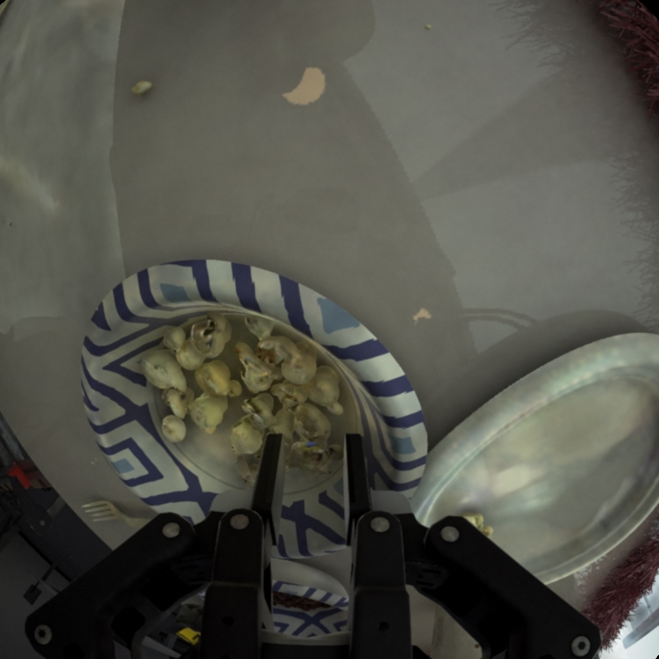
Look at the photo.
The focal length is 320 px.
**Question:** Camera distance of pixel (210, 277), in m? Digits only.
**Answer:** 0.086

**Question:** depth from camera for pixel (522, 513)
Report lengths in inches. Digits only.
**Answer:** 5.9

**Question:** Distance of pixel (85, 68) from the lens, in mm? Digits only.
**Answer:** 91

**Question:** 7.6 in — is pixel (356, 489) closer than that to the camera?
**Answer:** Yes.

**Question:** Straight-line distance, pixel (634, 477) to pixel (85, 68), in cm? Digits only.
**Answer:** 42.1

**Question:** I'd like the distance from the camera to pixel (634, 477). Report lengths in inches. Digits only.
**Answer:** 5.3

